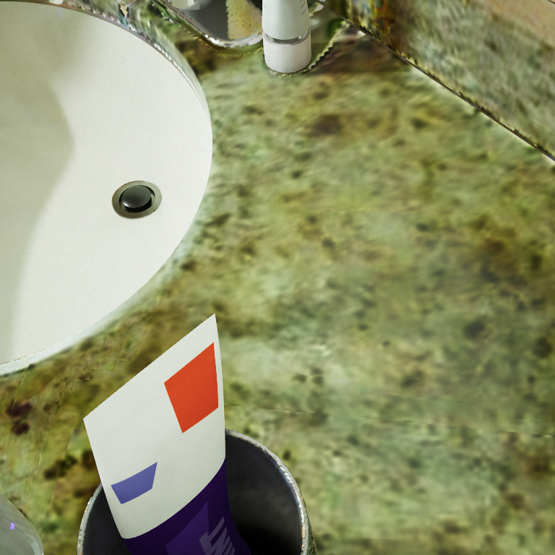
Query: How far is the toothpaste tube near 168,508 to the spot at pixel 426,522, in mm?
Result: 147
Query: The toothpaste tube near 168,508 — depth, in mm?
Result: 277
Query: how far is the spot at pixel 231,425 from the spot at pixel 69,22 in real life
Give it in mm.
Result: 449
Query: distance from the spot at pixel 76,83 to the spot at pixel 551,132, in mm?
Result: 444
